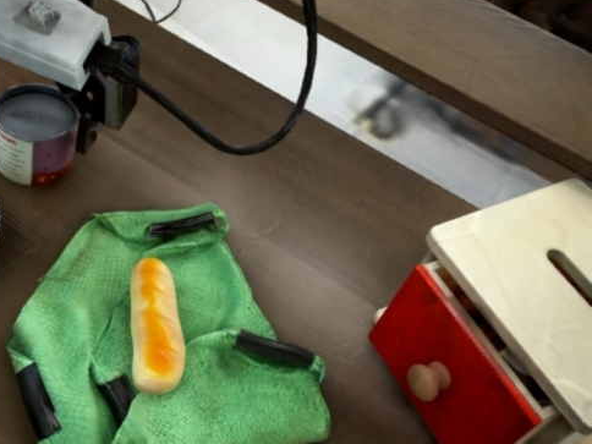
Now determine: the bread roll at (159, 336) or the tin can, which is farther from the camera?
the tin can
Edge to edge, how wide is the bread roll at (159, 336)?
approximately 1.2 inches
